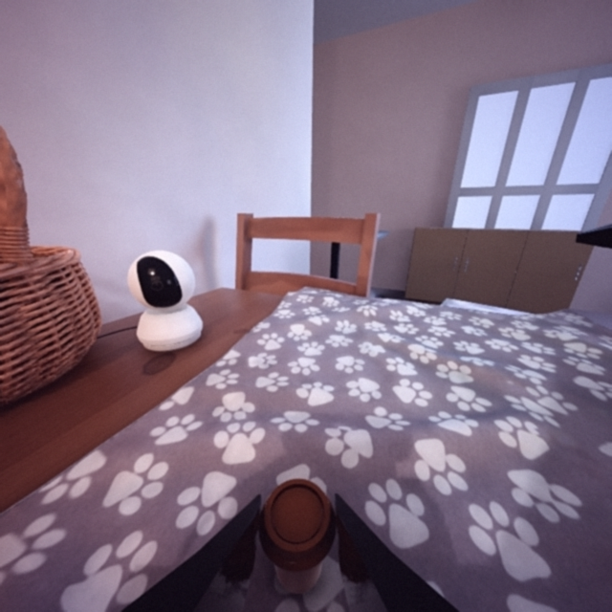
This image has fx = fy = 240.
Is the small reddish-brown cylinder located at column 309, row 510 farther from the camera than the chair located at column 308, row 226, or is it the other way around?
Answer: The chair.
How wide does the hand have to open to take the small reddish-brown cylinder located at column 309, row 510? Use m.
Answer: 0.028 m.
